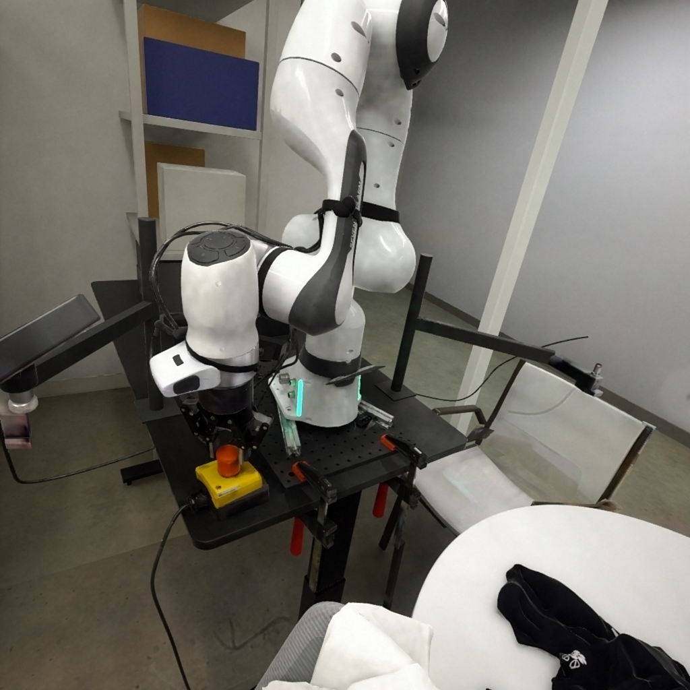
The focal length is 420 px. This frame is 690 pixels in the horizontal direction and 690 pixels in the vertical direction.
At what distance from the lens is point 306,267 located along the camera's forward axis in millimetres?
518

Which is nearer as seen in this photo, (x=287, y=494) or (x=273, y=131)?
(x=287, y=494)

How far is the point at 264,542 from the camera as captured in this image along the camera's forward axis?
1582mm

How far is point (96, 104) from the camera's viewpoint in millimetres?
1760

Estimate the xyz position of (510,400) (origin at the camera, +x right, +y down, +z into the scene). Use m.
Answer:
(0.596, 0.200, 1.530)

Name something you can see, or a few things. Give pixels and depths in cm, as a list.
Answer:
- emergency stop box [240, 494]: 65.9 cm
- emergency stop button [229, 459]: 64.2 cm

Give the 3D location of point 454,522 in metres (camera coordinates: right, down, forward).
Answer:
(0.321, 0.521, 1.246)

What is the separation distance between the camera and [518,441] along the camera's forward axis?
1.51 metres

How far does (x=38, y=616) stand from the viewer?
4.076 ft

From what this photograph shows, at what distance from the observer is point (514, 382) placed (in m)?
1.52

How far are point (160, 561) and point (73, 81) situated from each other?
1.87 meters

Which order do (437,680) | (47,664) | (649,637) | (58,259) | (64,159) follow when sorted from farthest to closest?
1. (58,259)
2. (64,159)
3. (47,664)
4. (649,637)
5. (437,680)

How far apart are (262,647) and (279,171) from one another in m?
2.06

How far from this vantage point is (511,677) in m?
0.61

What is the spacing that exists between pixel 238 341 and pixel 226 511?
0.30 metres

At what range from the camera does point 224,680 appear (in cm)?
116.8

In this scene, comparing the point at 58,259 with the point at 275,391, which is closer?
the point at 275,391

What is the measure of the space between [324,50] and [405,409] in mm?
738
